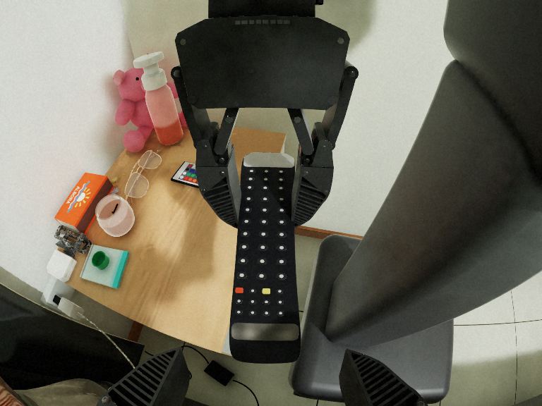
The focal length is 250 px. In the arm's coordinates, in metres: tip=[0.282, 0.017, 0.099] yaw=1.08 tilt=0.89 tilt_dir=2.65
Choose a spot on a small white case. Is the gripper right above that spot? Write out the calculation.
Small white case: pixel (62, 271)
Spot straight below the gripper: (264, 351)
Gap right in the image ≈ -0.369 m
Gap up in the image ≈ 0.091 m
Image right, in the arm's axes = (cos(yaw), sin(yaw)) = (cos(1.08), sin(1.08)) = (0.471, 0.882)
Image up, in the arm's axes = (-sin(yaw), cos(yaw)) = (-0.882, 0.471)
Move = gap right · image right + gap up · image up = -0.369 · (0.471, 0.882) + 0.091 · (-0.882, 0.471) = (-0.254, -0.283) m
New position = tip + move = (0.282, 0.017) + (-0.254, -0.283) = (0.028, -0.266) m
Distance to move = √((-0.254)² + (-0.283)²) = 0.380 m
Lined up (within 0.02 m)? 0.380 ≥ 0.02, so no
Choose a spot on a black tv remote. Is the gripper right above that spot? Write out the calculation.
Black tv remote: pixel (261, 304)
Spot straight below the gripper: (264, 351)
Gap right in the image ≈ -0.002 m
Gap up in the image ≈ 0.032 m
Image right, in the arm's axes = (cos(yaw), sin(yaw)) = (cos(1.08), sin(1.08)) = (0.471, 0.882)
Image up, in the arm's axes = (-sin(yaw), cos(yaw)) = (-0.882, 0.471)
Move = gap right · image right + gap up · image up = -0.002 · (0.471, 0.882) + 0.032 · (-0.882, 0.471) = (-0.029, 0.013) m
New position = tip + move = (0.282, 0.017) + (-0.029, 0.013) = (0.253, 0.030) m
Distance to move = √((-0.029)² + 0.013²) = 0.032 m
Lined up (within 0.02 m)? 0.032 ≥ 0.02, so no
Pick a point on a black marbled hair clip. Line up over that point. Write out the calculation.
Black marbled hair clip: pixel (69, 246)
Spot straight below the gripper: (264, 351)
Gap right in the image ≈ -0.364 m
Gap up in the image ≈ 0.139 m
Image right, in the arm's axes = (cos(yaw), sin(yaw)) = (cos(1.08), sin(1.08)) = (0.471, 0.882)
Image up, in the arm's axes = (-sin(yaw), cos(yaw)) = (-0.882, 0.471)
Move = gap right · image right + gap up · image up = -0.364 · (0.471, 0.882) + 0.139 · (-0.882, 0.471) = (-0.294, -0.256) m
New position = tip + move = (0.282, 0.017) + (-0.294, -0.256) = (-0.012, -0.239) m
Distance to move = √((-0.294)² + (-0.256)²) = 0.390 m
Lined up before moving (within 0.02 m)? 0.390 ≥ 0.02, so no
